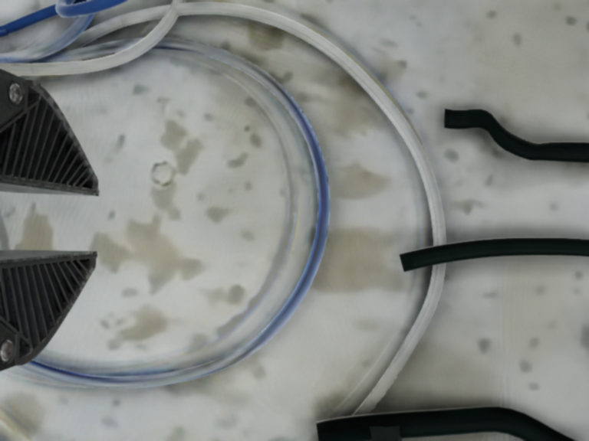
1. Tell me the horizontal and vertical moves to align the end effector with the black tie at 544,151. Answer in a sentence.
Shift it 15.8 cm right and 2.9 cm up.
2. What is the current distance between the fingertips and the black cable tie at 452,249? Answer in a sentence.
The fingertips are 15.4 cm from the black cable tie at 452,249.
3. Quick check: fingertips to the black tie at 544,151, along the approach axis, how far? Tell me briefly.
9.3 cm more.
4. how much further forward from the gripper tips to the point at 137,104
Tell me briefly.
Roughly 10.2 cm ahead of the tips.
5. Left or right: which way must the jaws travel to line up with the blue cable at 297,295? Answer in a sentence.
I'd say right.
6. What does the arm have to do, in the gripper's frame, to bring its fingertips to the point at 327,395? Tell me briefly.
Approximately 7.1 cm right, 7.3 cm down and 10.3 cm forward.
7. How far must the end effector move forward until its tips are level with the blue cable at 297,295? Tell me briefly.
Close to 9.9 cm.
8. Wrist camera view: which way, up or down, to aim the gripper at the blue cable at 297,295? Tell me briefly.
Looks like down.
